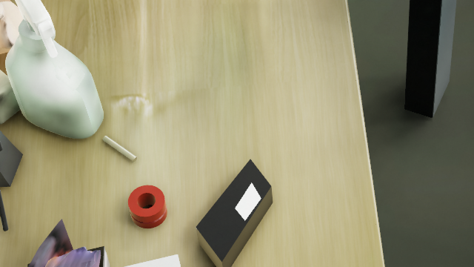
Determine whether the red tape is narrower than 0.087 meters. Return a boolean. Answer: True
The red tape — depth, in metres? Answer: Roughly 1.79 meters.
